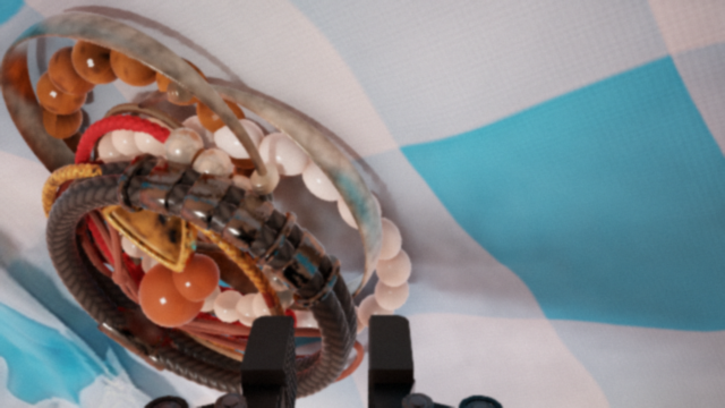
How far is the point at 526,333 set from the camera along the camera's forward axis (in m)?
0.17

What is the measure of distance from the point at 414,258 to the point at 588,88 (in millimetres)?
68

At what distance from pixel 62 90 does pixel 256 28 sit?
0.174ft

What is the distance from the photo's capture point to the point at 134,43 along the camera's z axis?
0.396 ft

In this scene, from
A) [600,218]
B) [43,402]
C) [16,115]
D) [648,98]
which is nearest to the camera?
[648,98]

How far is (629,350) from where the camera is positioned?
6.34 inches

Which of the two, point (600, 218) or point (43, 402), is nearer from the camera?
point (600, 218)

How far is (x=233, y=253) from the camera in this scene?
0.14 metres

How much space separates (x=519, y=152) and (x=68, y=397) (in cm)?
19.0

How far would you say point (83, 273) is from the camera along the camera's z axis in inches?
6.68

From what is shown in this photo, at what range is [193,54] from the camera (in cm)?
13.1

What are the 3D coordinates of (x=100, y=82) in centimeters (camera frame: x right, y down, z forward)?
(-5.3, -2.5, 14.0)

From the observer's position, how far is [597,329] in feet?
0.52

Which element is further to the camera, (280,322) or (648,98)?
(280,322)

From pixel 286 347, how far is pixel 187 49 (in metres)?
0.06

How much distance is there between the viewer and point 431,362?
18.7 centimetres

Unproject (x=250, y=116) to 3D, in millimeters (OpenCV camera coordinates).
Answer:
(-23, -18, 139)

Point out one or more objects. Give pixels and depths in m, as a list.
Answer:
- red string bracelet (114, 118): 0.139 m
- thin metal bangle (261, 183): 0.132 m
- pale bead bracelet (120, 145): 0.143 m
- dark red cord necklace (188, 277): 0.151 m
- dark braided bangle (279, 245): 0.132 m
